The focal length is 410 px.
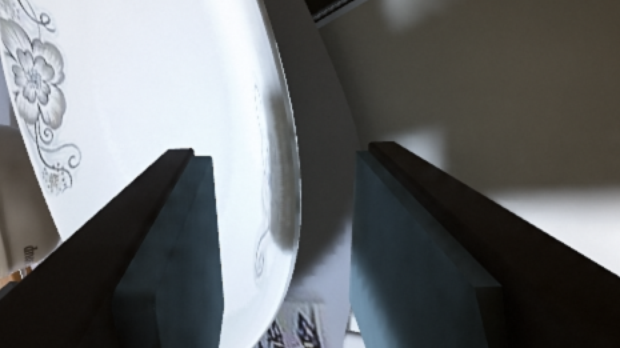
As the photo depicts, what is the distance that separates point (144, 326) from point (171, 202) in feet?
0.060

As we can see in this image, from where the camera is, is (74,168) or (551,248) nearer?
(551,248)

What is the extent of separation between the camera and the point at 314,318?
0.446ft

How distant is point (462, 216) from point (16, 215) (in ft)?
1.052

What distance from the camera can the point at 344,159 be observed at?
111mm

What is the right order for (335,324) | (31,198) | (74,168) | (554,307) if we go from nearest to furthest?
(554,307) → (335,324) → (74,168) → (31,198)

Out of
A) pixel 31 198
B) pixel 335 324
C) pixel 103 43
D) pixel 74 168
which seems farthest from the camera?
pixel 31 198

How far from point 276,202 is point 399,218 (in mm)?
41

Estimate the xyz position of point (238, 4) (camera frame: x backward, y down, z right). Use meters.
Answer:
(-0.077, -0.032, -0.014)

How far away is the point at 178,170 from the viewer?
52mm

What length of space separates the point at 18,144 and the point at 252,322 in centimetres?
28.2

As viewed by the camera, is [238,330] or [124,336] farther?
[238,330]

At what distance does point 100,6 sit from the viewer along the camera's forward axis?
0.169m

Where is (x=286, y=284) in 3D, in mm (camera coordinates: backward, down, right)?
(-84, 23, -5)

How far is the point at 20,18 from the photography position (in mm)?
195

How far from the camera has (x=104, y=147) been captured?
20.4 cm

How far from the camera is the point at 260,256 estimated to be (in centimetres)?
9.6

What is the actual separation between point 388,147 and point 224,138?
3.02 inches

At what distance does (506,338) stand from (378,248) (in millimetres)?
25

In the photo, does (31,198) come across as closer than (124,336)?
No

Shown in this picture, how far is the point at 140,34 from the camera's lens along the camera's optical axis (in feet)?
0.495

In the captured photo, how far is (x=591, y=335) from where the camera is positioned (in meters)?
0.023

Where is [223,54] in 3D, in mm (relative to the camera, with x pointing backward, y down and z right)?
(-115, -34, -25)
